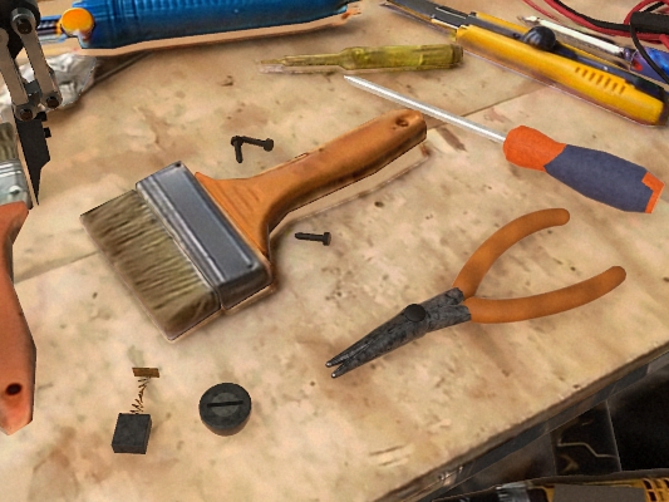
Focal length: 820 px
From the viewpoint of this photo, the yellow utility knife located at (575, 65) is 0.528 meters away.
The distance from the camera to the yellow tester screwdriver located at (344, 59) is 0.534 meters.
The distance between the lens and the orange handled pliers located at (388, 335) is 0.390 meters.
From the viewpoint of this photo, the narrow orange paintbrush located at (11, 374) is 0.358 meters away.
